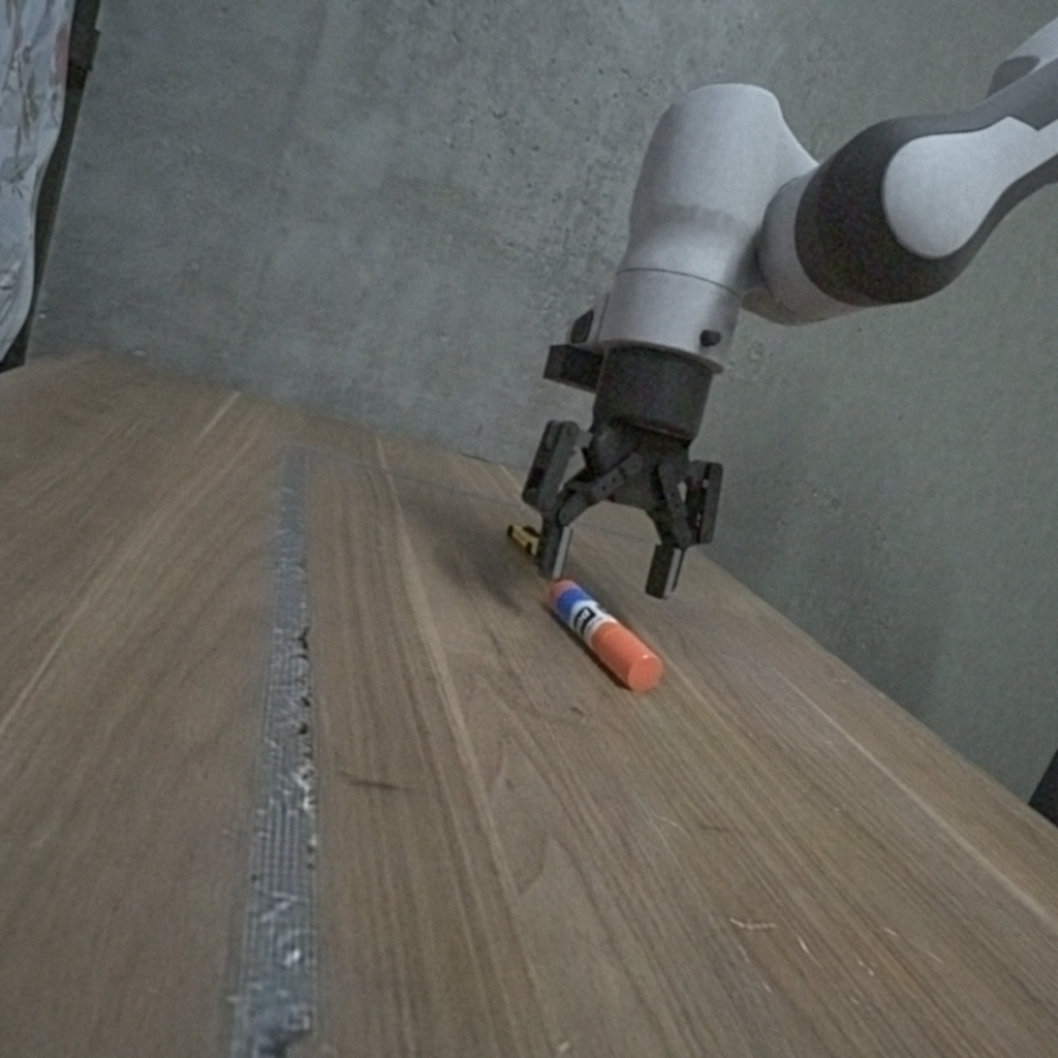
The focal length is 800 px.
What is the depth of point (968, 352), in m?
1.211
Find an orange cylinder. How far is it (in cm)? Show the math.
Location: (625, 653)
Opposite edges: (604, 636), (656, 683)
Size in the image = √((656 - 604)² + (683 - 636)²) = 70 px
Actual size ≈ 4.3 cm
Depth = focal length · actual size / size in the image = 800 · 4.3 / 70 = 49.1 cm
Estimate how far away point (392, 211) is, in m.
0.960
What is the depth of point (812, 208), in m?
0.456
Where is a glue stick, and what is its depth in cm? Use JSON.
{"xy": [596, 624], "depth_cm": 51.4}
